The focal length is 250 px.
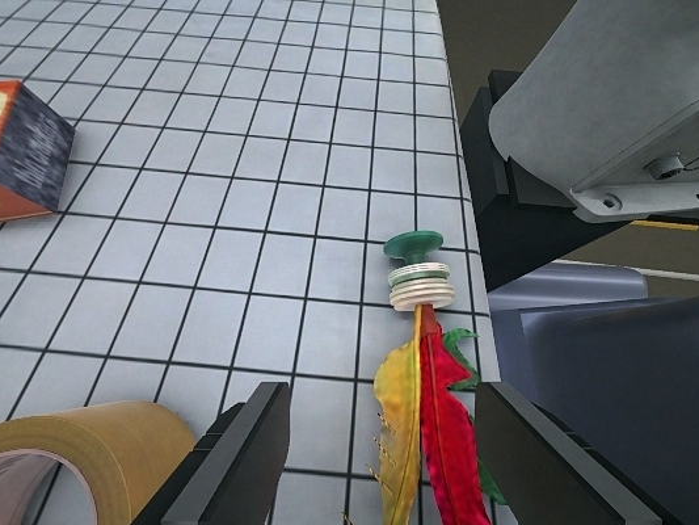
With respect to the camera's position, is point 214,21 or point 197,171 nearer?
point 197,171

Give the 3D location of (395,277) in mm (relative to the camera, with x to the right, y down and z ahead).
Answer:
(29, 9, 145)

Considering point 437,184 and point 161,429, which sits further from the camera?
point 437,184

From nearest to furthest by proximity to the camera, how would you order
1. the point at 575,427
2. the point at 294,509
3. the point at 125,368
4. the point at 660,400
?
the point at 294,509 < the point at 125,368 < the point at 660,400 < the point at 575,427

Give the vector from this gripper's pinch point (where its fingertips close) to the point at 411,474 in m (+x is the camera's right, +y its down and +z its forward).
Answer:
(0.018, 0.050, 0.041)

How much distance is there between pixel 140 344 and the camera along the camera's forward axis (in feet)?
0.52

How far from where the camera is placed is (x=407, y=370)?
0.13m

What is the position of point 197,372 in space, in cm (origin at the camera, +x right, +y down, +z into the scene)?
(-9.1, 6.6, 15.3)

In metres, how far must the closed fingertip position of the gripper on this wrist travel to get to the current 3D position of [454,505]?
0.08

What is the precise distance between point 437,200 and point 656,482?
0.27 m

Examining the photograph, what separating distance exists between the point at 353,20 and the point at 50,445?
1.425 feet

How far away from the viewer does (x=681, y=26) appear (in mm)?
117

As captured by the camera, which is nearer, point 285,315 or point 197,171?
point 285,315

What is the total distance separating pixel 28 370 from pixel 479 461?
0.866 feet

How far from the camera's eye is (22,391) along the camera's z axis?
15.0cm

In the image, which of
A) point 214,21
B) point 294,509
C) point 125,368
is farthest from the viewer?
point 214,21

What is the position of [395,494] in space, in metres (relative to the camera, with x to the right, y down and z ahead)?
(0.021, 0.099, 0.105)

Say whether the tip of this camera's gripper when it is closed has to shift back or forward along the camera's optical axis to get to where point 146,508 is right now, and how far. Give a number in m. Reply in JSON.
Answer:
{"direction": "back", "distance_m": 0.028}

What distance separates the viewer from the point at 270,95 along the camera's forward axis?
247 mm

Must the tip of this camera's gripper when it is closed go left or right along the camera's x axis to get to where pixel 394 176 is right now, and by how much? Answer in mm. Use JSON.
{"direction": "right", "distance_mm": 30}

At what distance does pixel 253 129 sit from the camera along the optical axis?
9.01 inches

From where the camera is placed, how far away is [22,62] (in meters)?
0.26

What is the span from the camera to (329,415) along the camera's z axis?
0.14 metres

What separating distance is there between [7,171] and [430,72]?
357 millimetres

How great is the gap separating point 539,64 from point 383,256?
7.44 inches

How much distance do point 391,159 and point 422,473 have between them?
0.22 m

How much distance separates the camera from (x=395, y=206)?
197 mm
